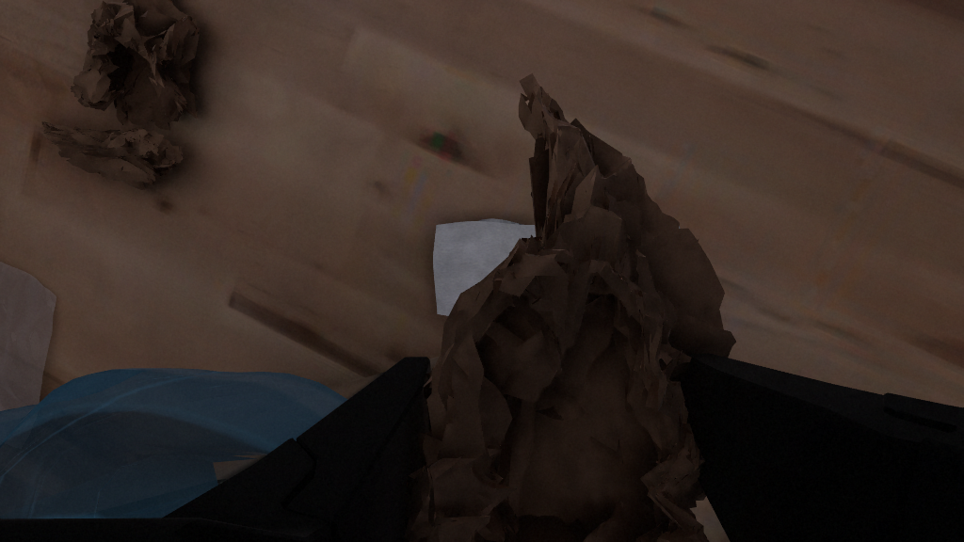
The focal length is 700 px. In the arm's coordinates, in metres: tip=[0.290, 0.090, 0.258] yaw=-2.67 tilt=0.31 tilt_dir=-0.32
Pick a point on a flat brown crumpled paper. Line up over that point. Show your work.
Flat brown crumpled paper: pixel (111, 156)
Where the gripper would land: (617, 247)
Gap right in the picture ≈ -0.278 m
Gap up in the picture ≈ 0.047 m
Picture right, in the arm's axes = (cos(yaw), sin(yaw)) = (cos(-2.67), sin(-2.67)) = (-0.891, -0.454)
Picture up, in the arm's axes = (-sin(yaw), cos(yaw)) = (0.454, -0.891)
Move = gap right * picture right + gap up * picture up = -0.278 * (-0.891, -0.454) + 0.047 * (0.454, -0.891) = (0.269, 0.084) m
Goal = tip + move = (0.290, 0.090) + (0.269, 0.084) = (0.559, 0.174) m
Length of the move = sqrt(0.269^2 + 0.084^2) = 0.282 m
Already lined up (within 0.02 m)? 0.282 >= 0.02, so no
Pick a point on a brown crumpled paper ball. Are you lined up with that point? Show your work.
Brown crumpled paper ball: pixel (134, 46)
Where the gripper would land: (617, 247)
Gap right in the picture ≈ -0.248 m
Gap up in the picture ≈ 0.103 m
Picture right, in the arm's axes = (cos(yaw), sin(yaw)) = (cos(-2.67), sin(-2.67)) = (-0.891, -0.454)
Picture up, in the arm's axes = (-sin(yaw), cos(yaw)) = (0.454, -0.891)
Move = gap right * picture right + gap up * picture up = -0.248 * (-0.891, -0.454) + 0.103 * (0.454, -0.891) = (0.268, 0.021) m
Goal = tip + move = (0.290, 0.090) + (0.268, 0.021) = (0.558, 0.111) m
Length of the move = sqrt(0.268^2 + 0.021^2) = 0.269 m
Lined up (within 0.02 m)? 0.269 >= 0.02, so no
